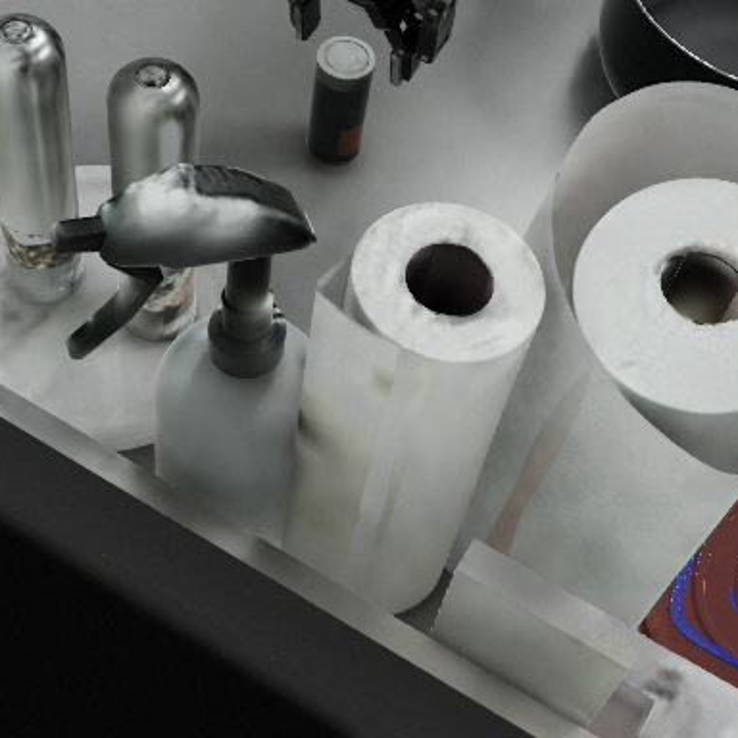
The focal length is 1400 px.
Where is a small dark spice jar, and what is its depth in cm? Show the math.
Position in the image: (344, 120)
Endpoints: (309, 118), (364, 126)
Apparent size = sqrt((364 - 309)^2 + (126 - 118)^2) = 56 px
Real size: about 3.9 cm
Depth = focal length * real size / apparent size = 1400 * 3.9 / 56 = 97.5 cm
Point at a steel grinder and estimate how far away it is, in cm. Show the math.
Position in the image: (45, 268)
Endpoints: (4, 253), (80, 283)
Apparent size = sqrt((80 - 4)^2 + (283 - 253)^2) = 82 px
Real size: about 5.5 cm
Depth = focal length * real size / apparent size = 1400 * 5.5 / 82 = 93.9 cm
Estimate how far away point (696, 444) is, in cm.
60.6
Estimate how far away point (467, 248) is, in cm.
62.6
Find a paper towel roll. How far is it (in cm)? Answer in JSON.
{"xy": [473, 318], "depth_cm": 60.6}
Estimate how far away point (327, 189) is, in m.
1.002
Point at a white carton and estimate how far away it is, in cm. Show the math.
Position in the image: (535, 644)
Endpoints: (447, 586), (618, 684)
Apparent size = sqrt((618 - 447)^2 + (684 - 586)^2) = 197 px
Real size: about 9.0 cm
Depth = focal length * real size / apparent size = 1400 * 9.0 / 197 = 64.0 cm
